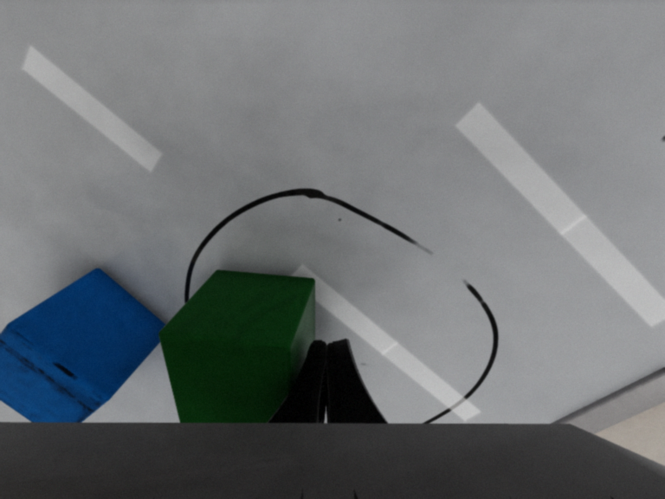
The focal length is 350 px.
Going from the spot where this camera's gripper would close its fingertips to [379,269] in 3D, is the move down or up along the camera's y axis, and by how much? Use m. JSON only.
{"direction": "up", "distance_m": 0.036}

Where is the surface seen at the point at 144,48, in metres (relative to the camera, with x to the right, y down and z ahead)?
(-0.070, -0.075, 0.131)

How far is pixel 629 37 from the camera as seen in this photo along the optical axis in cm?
10.9

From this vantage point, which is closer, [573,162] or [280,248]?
[573,162]

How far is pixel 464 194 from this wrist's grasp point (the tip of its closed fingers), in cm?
8.7

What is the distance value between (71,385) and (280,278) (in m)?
0.095

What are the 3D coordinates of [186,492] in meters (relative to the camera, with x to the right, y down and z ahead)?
(-0.009, 0.015, 0.021)

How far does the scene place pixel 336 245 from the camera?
0.504 feet

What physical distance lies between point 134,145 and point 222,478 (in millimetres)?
158

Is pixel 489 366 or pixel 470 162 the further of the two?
pixel 489 366

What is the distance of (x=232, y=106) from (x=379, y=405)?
16.3cm

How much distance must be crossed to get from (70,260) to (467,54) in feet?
0.661

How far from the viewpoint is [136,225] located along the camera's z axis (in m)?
0.164

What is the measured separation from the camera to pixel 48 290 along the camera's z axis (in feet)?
0.623

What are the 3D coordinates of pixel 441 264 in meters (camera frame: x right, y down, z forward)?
(0.047, 0.006, 0.150)

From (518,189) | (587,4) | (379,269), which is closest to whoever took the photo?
(587,4)

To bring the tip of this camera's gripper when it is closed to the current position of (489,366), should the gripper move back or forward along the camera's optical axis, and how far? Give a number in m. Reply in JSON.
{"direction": "forward", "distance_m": 0.020}

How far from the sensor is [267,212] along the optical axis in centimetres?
15.2

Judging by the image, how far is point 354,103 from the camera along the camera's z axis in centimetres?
12.8

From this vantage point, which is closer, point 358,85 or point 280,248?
point 358,85

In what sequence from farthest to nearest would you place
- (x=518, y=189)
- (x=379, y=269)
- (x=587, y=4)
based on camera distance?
(x=379, y=269), (x=518, y=189), (x=587, y=4)

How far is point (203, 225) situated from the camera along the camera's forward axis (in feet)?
0.522

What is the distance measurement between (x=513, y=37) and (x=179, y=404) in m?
0.177

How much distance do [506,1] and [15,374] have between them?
22.9cm

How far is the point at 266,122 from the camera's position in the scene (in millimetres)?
136

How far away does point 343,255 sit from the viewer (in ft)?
0.509

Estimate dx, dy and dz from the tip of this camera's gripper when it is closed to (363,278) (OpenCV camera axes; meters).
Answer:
(0.017, -0.032, 0.010)
